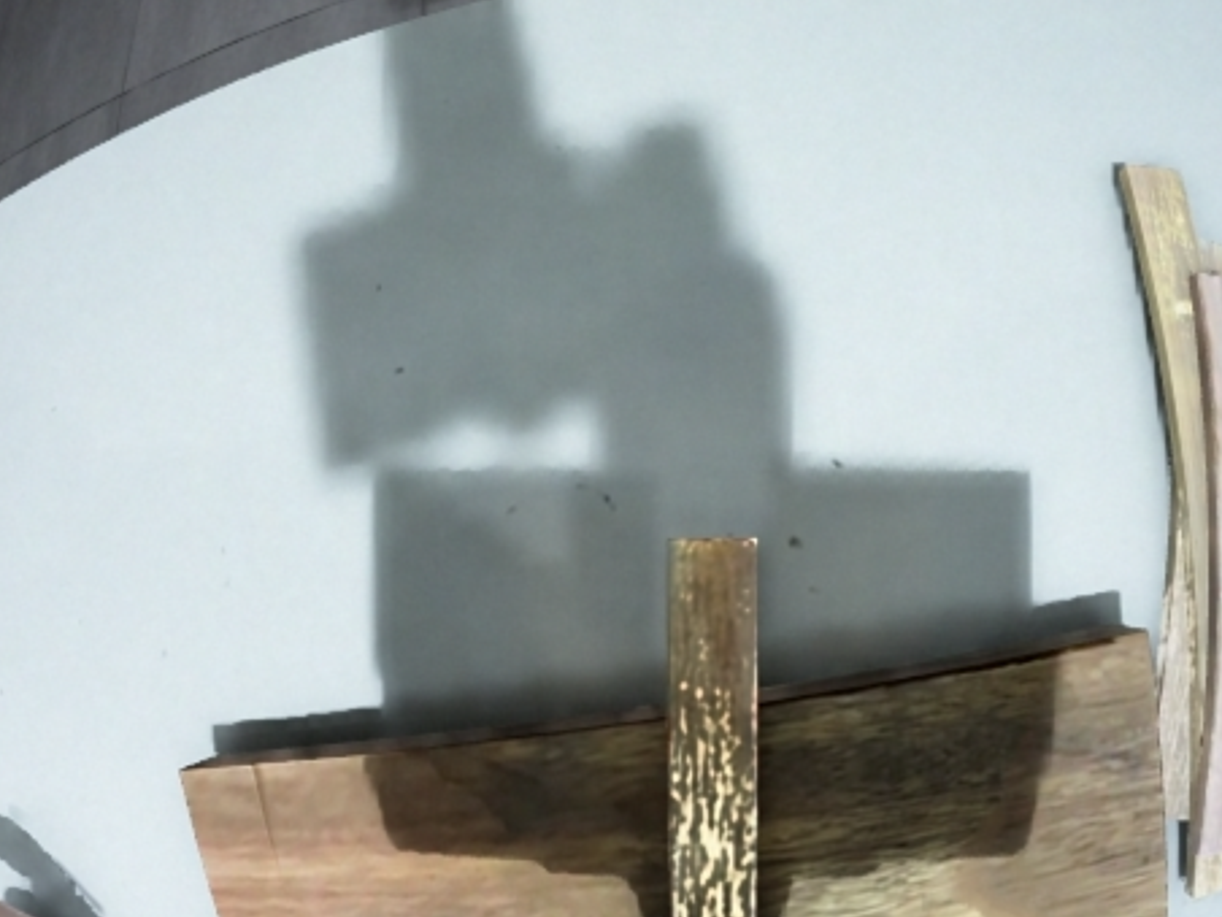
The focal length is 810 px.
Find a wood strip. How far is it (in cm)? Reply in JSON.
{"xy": [720, 783], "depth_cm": 18.1}
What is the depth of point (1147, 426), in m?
0.220
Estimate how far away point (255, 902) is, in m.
0.197
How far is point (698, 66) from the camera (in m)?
0.220
